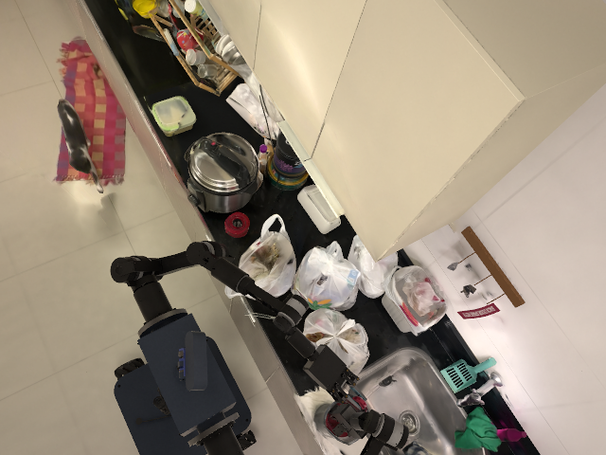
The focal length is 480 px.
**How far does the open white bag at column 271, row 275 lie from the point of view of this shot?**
5.5 feet.

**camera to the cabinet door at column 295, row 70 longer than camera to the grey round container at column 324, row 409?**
No.

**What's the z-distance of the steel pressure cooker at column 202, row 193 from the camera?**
5.7 feet.

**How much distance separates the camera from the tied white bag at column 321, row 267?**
5.5 feet.

